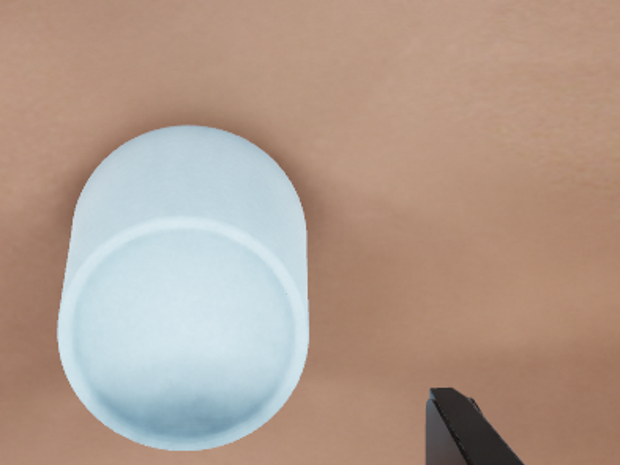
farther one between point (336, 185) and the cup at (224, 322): Point (336, 185)
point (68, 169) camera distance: 27.3 cm
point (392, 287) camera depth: 29.6 cm
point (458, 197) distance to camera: 29.0 cm
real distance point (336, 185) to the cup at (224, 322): 8.7 cm
